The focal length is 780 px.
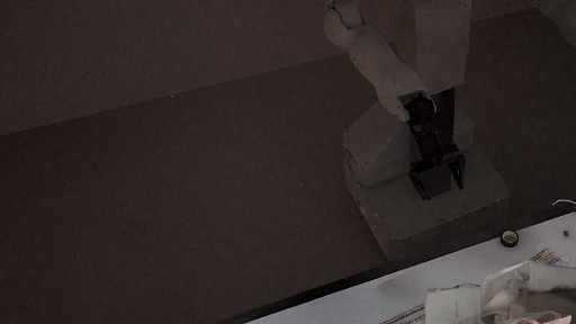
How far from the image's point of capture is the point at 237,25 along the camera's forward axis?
3.624m

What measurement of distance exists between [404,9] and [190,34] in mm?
1539

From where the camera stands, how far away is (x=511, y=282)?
63.38 inches

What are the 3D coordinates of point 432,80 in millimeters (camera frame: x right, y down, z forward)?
(457, -258, 2451)

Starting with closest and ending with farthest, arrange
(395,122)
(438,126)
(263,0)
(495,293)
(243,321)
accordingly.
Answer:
(495,293)
(243,321)
(438,126)
(395,122)
(263,0)

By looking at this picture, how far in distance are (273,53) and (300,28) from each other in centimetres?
18.6

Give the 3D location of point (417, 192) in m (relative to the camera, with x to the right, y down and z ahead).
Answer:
(0.495, 0.118, 2.953)

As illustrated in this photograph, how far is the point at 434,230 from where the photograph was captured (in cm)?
285.8

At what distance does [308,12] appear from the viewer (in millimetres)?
3653

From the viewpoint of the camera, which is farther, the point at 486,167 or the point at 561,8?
the point at 486,167

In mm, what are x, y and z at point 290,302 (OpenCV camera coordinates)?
(8, 380, 2102)

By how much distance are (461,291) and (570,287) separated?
22.1 cm

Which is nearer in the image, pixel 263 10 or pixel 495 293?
pixel 495 293

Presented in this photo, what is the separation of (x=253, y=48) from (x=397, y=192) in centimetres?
118.0

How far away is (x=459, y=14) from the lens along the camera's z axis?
2.291 m

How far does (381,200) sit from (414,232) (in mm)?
190

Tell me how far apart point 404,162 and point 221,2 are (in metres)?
1.174

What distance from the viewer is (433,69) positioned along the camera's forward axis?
2417 millimetres

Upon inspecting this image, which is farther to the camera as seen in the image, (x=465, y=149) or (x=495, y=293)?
(x=465, y=149)

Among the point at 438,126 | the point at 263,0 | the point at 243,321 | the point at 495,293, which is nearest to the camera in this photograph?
the point at 495,293

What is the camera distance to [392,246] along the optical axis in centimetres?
288.1

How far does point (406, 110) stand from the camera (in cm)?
194.8

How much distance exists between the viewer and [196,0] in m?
3.478
